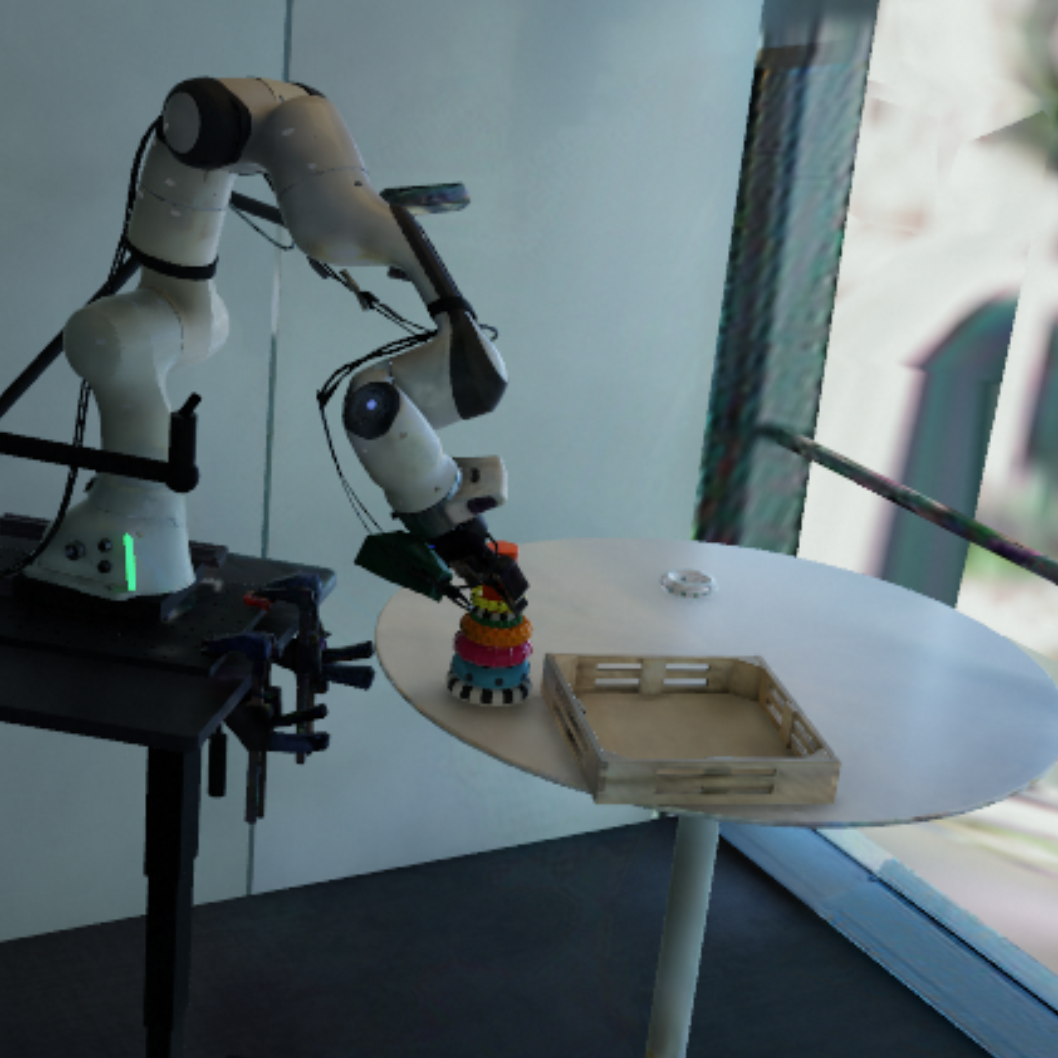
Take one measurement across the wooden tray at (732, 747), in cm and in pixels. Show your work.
True size ~ 30.2 cm
Edge pixels: (558, 728), (816, 728)
Size in pixels = 816 - 558 = 258 px
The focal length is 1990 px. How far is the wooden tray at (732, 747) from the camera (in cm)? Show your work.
Depth = focal length * true size / size in pixels = 1990 * 30.2 / 258 = 232.9 cm
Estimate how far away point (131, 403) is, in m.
2.493
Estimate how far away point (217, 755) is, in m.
2.607
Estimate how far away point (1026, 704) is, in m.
2.593
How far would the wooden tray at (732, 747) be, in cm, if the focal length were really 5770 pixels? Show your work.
Depth = focal length * true size / size in pixels = 5770 * 30.2 / 258 = 675.4 cm
